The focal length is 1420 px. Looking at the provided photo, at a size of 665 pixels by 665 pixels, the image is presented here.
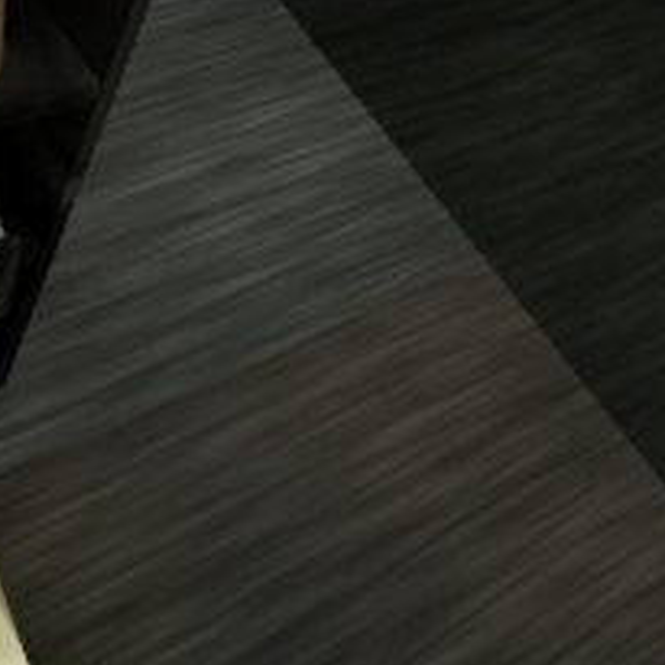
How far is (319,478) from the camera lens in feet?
8.956

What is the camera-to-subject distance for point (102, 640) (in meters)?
2.359

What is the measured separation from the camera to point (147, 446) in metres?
2.617

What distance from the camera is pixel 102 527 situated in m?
2.483

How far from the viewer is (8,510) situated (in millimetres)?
2428

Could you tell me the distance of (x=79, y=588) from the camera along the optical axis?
7.864 ft

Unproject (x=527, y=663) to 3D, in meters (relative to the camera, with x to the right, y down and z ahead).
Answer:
(0.371, 0.630, 2.677)

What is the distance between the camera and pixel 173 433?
2656 mm

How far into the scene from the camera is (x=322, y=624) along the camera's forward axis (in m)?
2.548

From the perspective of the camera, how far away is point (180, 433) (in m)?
2.662
